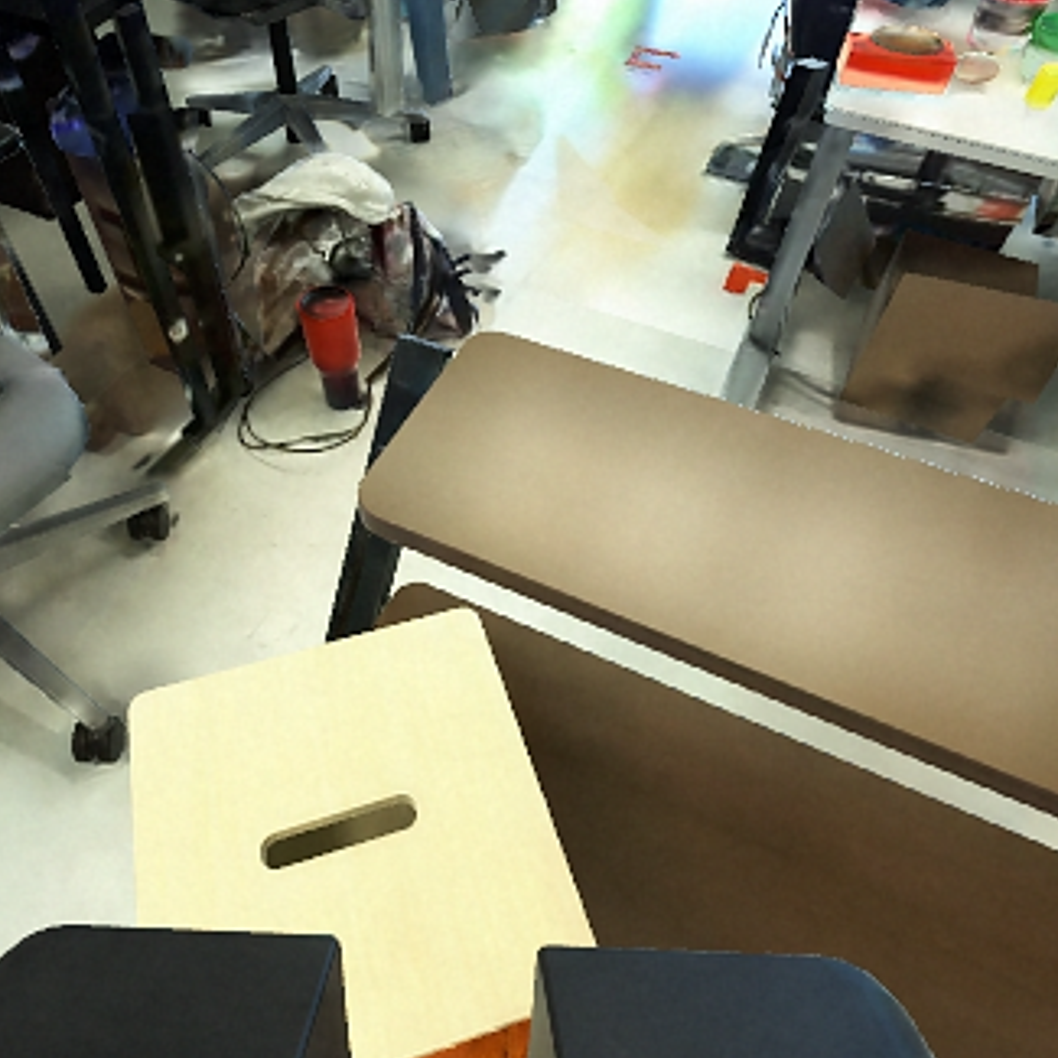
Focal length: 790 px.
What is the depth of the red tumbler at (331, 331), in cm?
152.4
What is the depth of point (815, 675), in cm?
31.0
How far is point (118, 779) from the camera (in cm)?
111.4
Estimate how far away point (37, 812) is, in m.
1.09
